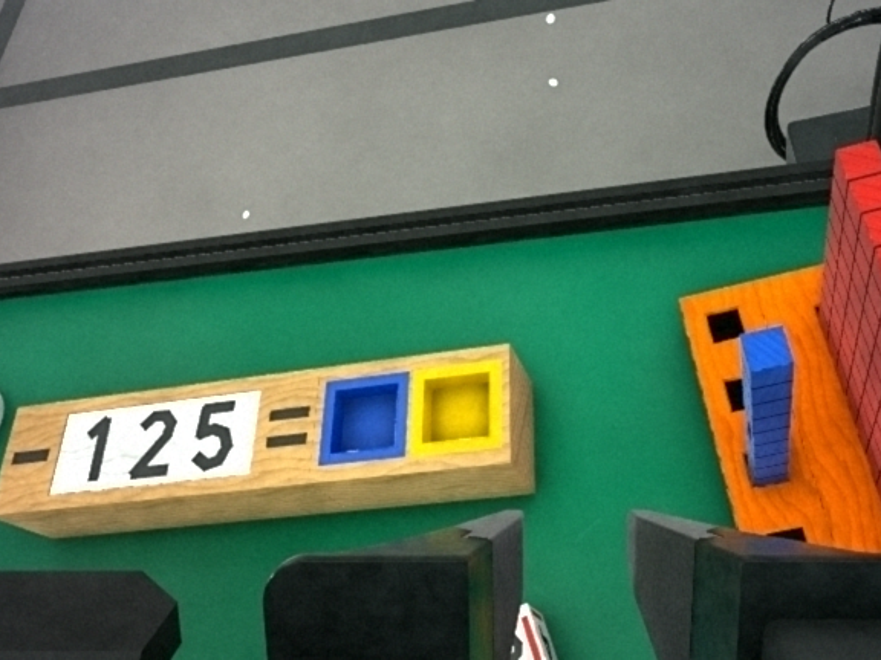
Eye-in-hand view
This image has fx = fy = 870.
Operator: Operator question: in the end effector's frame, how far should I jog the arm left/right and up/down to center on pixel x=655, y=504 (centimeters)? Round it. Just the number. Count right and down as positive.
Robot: [+5, +9]
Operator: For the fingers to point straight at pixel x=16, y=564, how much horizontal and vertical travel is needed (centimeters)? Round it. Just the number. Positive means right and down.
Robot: [-29, +15]
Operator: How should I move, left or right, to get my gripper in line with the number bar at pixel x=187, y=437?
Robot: left
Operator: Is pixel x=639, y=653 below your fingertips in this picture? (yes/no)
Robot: yes
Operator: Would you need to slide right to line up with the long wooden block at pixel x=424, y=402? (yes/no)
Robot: no
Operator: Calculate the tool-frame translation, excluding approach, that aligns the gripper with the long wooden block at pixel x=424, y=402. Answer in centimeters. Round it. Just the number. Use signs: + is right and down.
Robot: [-6, +4]
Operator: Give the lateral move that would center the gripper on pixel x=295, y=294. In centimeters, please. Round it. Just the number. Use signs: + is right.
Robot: -15
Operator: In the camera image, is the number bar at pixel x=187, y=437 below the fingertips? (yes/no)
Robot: no
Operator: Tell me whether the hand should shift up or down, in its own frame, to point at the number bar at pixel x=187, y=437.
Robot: down
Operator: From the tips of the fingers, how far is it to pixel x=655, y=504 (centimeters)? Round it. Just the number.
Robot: 23
